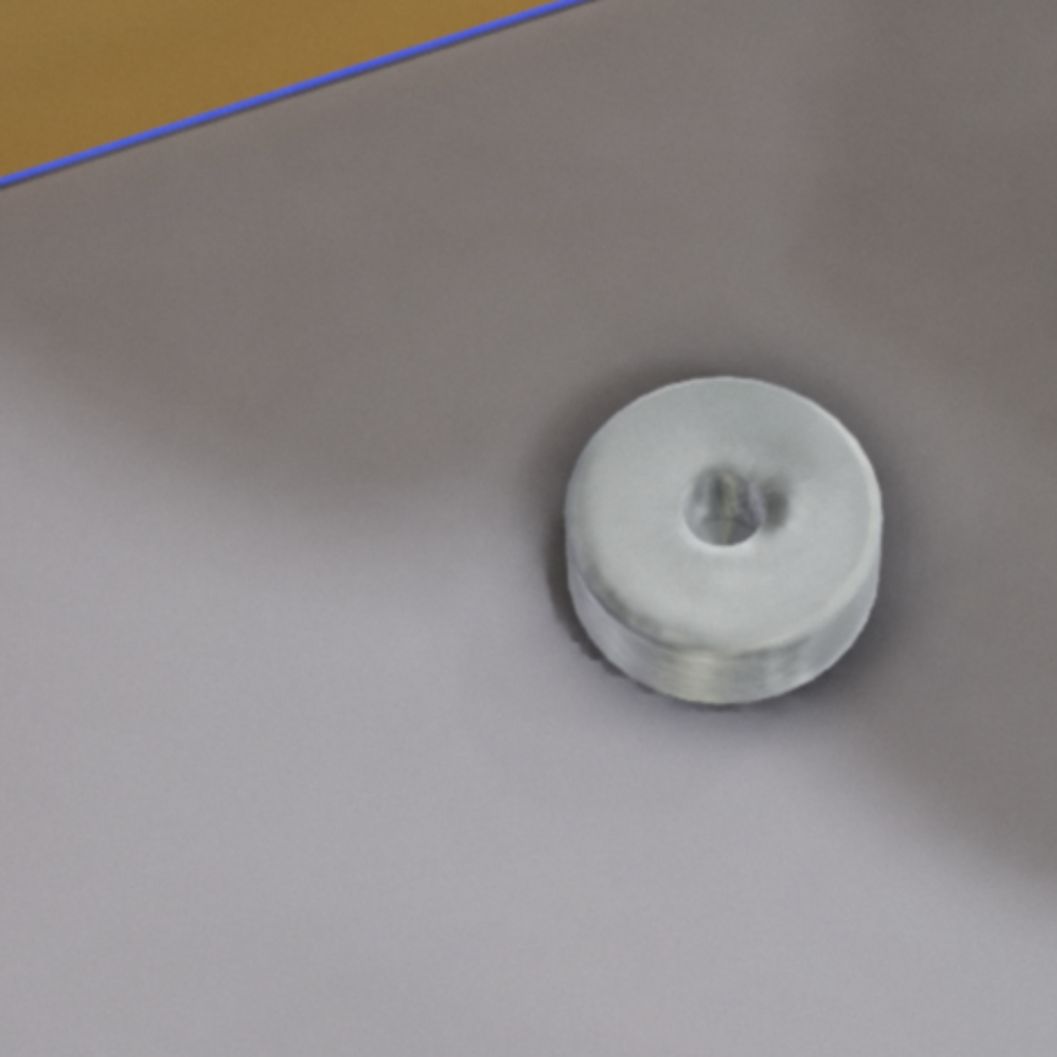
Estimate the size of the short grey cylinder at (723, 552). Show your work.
Actual span ≈ 2.6 cm
Edges: (723, 376), (723, 702)
Span in pixels = 702 - 376 = 326 px
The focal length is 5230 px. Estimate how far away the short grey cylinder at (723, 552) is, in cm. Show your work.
Depth = focal length · actual span / span in pixels = 5230 · 2.6 / 326 = 41.7 cm
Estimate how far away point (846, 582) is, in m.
0.40
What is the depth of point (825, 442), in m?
0.41
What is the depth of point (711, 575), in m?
0.40
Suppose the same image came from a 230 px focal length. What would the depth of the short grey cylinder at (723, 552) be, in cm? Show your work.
Depth = focal length · actual span / span in pixels = 230 · 2.6 / 326 = 1.8 cm
